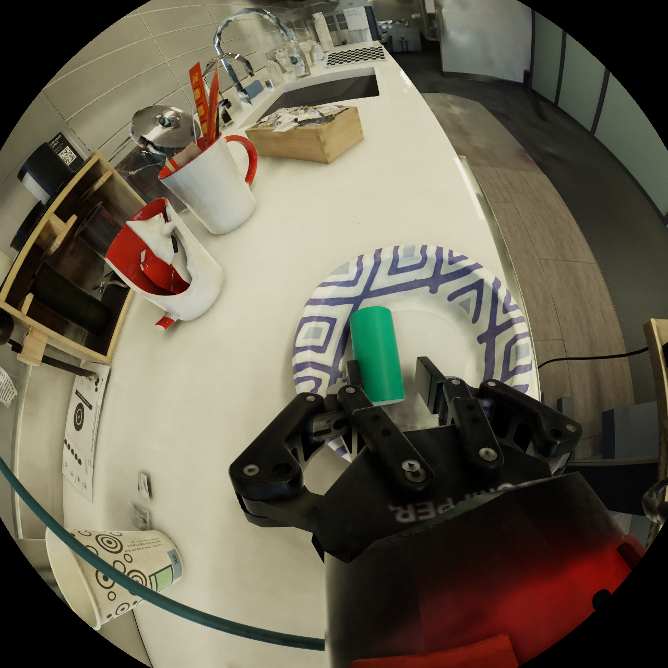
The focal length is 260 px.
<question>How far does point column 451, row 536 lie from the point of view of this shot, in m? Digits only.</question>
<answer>0.030</answer>
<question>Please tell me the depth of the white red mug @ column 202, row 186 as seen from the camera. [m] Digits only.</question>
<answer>0.231</answer>
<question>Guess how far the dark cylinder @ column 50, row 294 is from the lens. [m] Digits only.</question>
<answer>0.196</answer>
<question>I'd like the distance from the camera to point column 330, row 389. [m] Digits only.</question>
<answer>0.132</answer>
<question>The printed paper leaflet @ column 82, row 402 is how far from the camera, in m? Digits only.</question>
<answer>0.258</answer>
